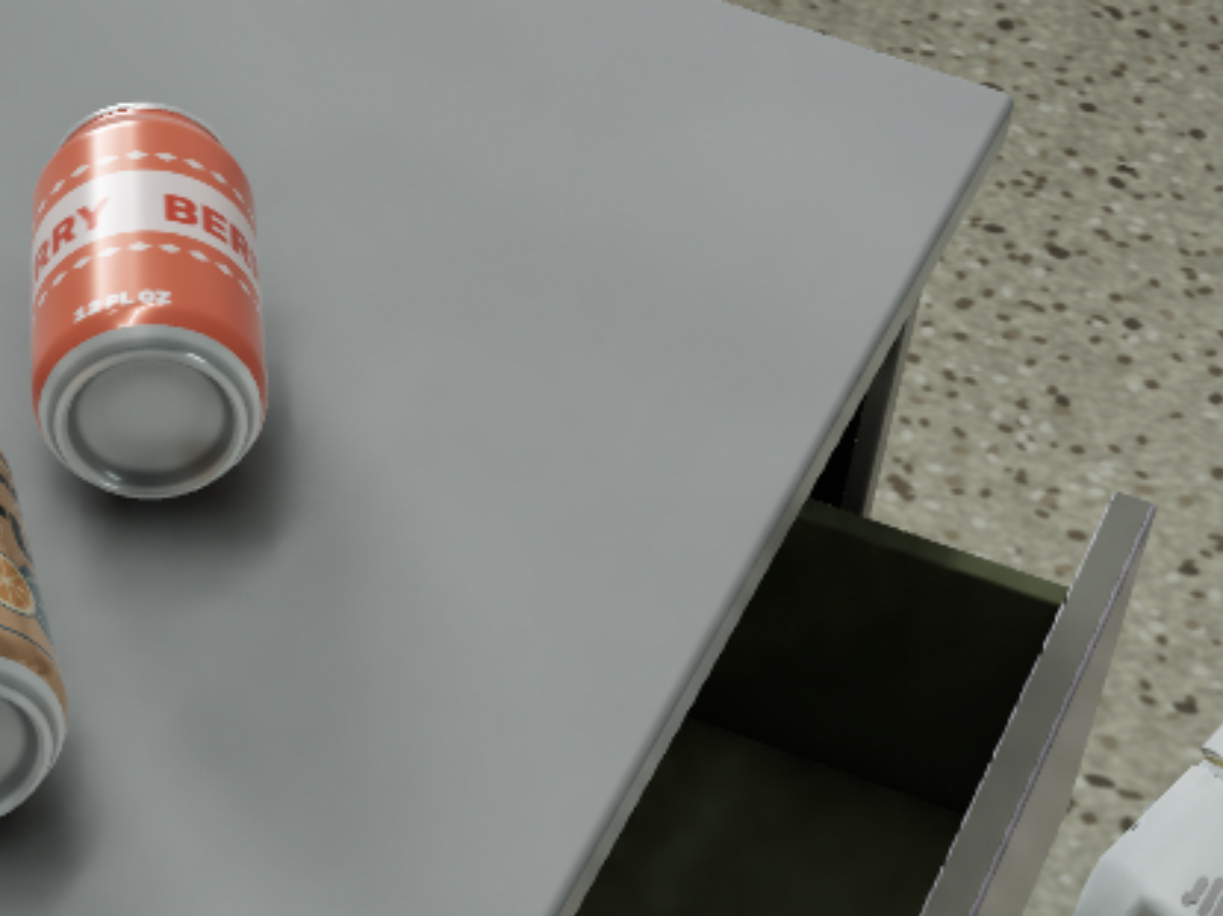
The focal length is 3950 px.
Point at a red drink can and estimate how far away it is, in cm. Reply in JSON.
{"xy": [148, 357], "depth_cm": 107.2}
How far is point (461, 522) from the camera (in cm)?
112.8
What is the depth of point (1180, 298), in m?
2.761
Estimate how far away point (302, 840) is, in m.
1.026
